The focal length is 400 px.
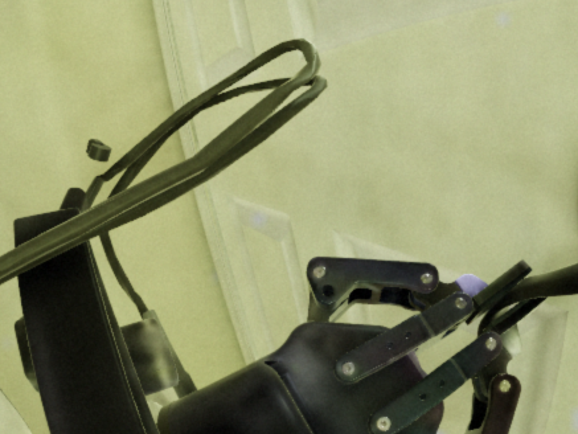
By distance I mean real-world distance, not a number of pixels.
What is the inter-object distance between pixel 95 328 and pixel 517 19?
0.728ft

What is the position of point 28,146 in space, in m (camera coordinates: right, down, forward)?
(-0.523, -0.149, 0.688)

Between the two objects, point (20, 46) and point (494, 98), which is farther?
point (20, 46)

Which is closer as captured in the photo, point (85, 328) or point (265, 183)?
point (85, 328)

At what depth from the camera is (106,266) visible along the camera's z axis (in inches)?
31.58

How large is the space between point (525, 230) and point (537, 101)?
75mm

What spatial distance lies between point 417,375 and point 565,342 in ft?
0.402

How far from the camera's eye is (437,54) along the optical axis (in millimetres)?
224

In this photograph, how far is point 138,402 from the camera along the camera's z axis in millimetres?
79

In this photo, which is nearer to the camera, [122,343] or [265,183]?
[122,343]

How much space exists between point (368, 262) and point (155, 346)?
108 millimetres

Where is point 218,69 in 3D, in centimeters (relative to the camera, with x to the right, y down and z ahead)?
(-10.7, -22.4, 57.8)

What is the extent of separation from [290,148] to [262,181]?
4.38 inches

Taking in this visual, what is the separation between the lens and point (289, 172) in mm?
459

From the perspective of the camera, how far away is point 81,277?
0.091 meters

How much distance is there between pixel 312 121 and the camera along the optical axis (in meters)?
0.379

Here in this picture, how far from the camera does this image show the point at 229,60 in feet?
1.735

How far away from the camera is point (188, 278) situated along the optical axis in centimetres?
89.9

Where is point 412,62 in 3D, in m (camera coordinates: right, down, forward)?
(0.080, -0.103, 0.245)

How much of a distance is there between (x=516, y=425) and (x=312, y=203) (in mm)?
295

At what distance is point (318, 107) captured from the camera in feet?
1.192

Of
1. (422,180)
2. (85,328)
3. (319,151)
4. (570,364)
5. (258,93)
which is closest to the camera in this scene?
(85,328)

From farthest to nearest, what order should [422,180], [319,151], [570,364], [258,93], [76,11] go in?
1. [76,11]
2. [258,93]
3. [319,151]
4. [422,180]
5. [570,364]
